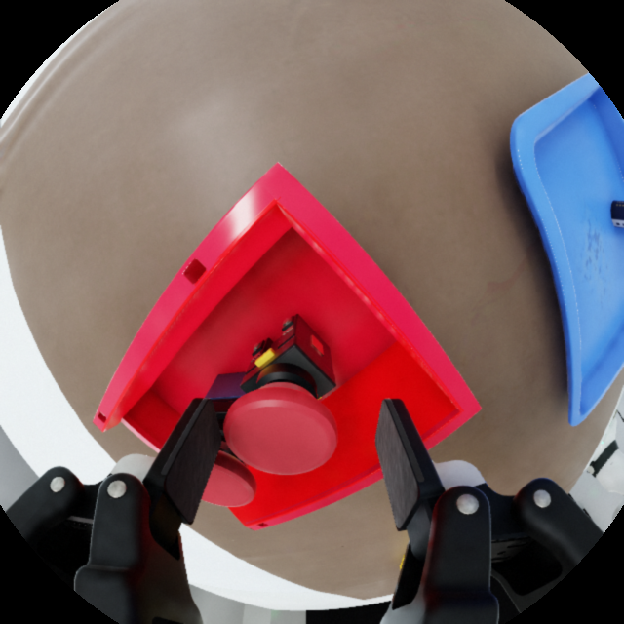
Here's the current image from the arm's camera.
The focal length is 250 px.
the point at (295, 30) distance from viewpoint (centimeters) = 9.0
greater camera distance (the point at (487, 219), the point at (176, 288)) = point at (487, 219)
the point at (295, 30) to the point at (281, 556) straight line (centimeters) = 61.4
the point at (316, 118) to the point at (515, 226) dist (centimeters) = 15.0
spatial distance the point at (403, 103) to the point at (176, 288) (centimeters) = 15.8
